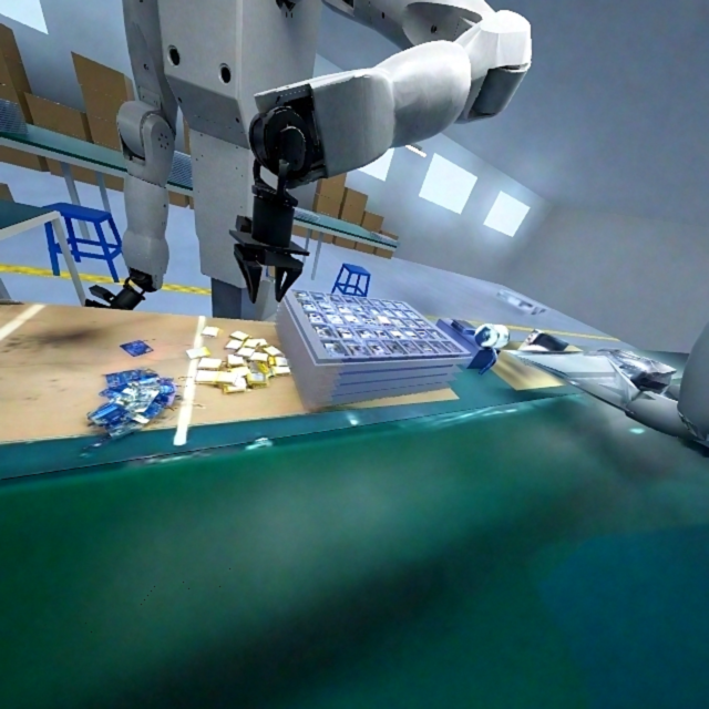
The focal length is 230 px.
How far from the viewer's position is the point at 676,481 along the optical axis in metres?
0.553

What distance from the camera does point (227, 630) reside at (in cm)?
19.1

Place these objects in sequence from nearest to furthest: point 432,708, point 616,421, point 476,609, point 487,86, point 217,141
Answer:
point 432,708, point 476,609, point 487,86, point 217,141, point 616,421

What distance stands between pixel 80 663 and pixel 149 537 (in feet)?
0.236

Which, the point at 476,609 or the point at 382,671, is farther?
the point at 476,609

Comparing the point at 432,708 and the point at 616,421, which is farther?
the point at 616,421

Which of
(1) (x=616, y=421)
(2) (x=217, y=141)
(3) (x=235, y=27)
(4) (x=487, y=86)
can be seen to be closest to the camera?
(4) (x=487, y=86)

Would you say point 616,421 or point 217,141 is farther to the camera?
point 616,421

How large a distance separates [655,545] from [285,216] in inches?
30.97

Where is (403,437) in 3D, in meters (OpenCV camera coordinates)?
(0.088, 0.148, 0.418)

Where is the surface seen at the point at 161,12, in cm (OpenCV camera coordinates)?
(-39.6, -70.1, 47.7)

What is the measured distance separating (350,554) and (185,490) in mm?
197

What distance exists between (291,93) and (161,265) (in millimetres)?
819

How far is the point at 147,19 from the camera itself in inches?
21.64

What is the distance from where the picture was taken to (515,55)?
0.373 metres

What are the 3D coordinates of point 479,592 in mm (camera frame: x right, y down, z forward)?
(141, 268, 262)

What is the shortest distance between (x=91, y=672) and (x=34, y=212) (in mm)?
1283

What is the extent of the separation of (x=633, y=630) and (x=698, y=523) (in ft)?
1.285

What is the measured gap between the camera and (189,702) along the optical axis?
0.531 ft

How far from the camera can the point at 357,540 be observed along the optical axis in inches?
10.59

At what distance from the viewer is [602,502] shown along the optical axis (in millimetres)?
429

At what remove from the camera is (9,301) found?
1.251 feet

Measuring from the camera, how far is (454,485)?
1.201 feet
